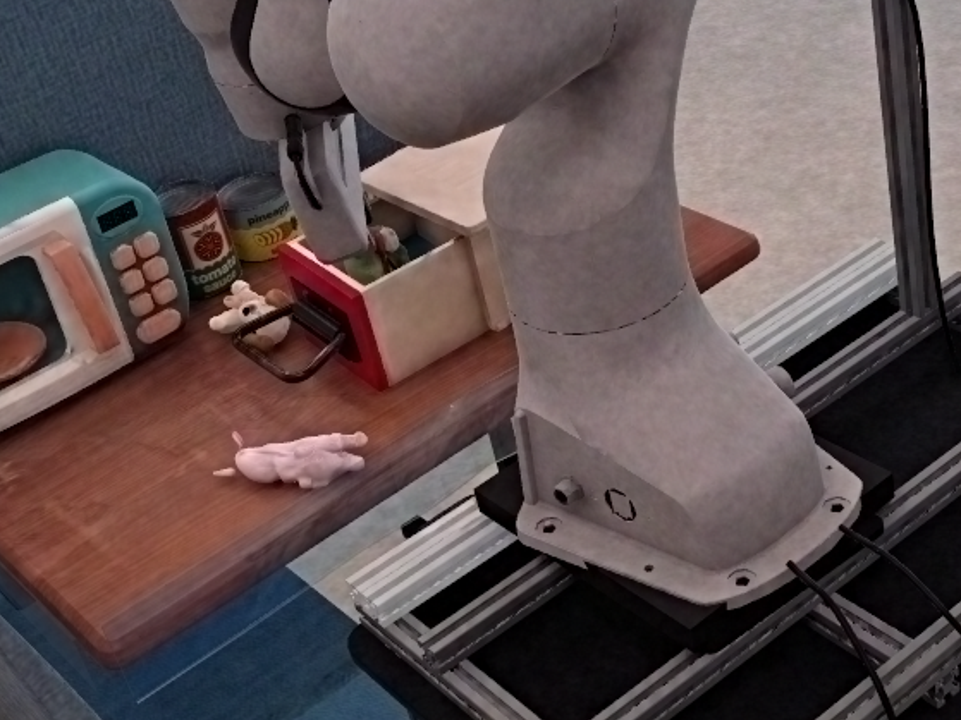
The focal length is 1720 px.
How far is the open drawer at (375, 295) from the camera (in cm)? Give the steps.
Real size ≈ 17.7 cm
Endpoints: (249, 359), (467, 250)
Size in pixels = √((467 - 249)² + (359 - 250)²) = 244 px
Distance = focal length × real size / size in pixels = 1720 × 17.7 / 244 = 124.8 cm
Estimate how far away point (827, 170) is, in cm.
275.9
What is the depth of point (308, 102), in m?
1.036
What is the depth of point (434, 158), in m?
1.333
